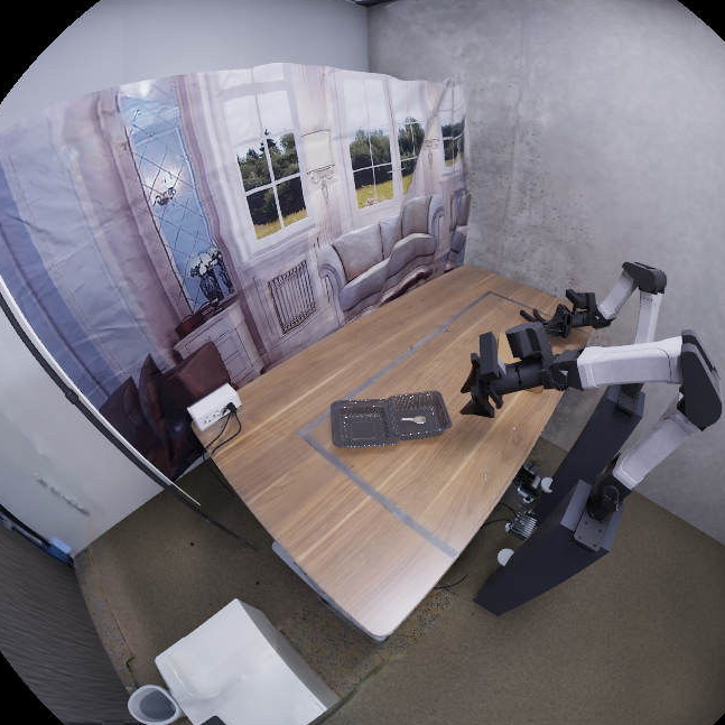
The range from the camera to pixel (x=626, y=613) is eighty-three centimetres.
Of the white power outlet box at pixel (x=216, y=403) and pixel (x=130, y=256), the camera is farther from the white power outlet box at pixel (x=216, y=403).
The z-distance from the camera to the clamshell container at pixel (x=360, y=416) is eighty-two centimetres.
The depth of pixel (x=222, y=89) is forty-nine centimetres.
